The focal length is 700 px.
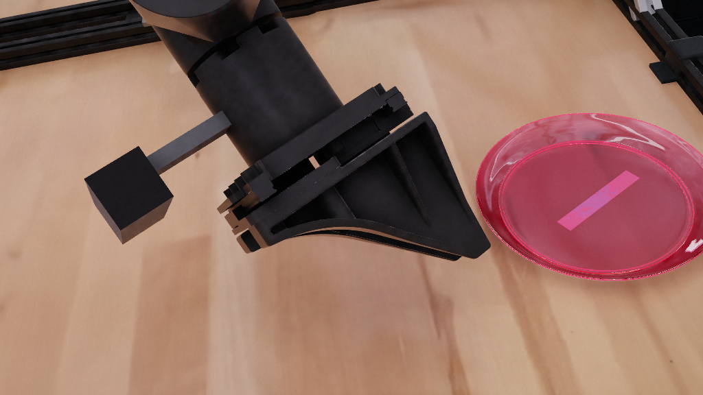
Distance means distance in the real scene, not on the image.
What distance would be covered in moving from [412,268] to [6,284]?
0.287 m

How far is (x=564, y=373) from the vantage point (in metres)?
0.393

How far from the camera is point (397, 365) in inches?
16.15

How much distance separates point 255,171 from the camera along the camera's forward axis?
31.0cm

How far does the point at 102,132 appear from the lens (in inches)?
24.09

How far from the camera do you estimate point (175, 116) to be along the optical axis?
61.4 centimetres

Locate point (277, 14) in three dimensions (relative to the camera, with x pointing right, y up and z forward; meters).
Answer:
(-0.036, 0.090, 0.344)

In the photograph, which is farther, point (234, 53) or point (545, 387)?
point (545, 387)

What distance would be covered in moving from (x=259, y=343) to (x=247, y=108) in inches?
6.68

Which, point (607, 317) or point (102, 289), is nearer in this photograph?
point (607, 317)

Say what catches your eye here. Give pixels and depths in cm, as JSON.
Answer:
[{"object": "pink clear plate", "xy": [585, 216], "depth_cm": 46.9}]

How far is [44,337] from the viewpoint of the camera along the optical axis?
1.507ft

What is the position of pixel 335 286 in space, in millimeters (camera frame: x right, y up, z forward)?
(-10, -58, 458)

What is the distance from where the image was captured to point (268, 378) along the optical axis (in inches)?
16.37

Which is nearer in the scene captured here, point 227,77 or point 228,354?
point 227,77

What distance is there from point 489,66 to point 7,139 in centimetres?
42.7

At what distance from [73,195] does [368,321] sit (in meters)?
0.272

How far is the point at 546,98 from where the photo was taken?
22.25 inches
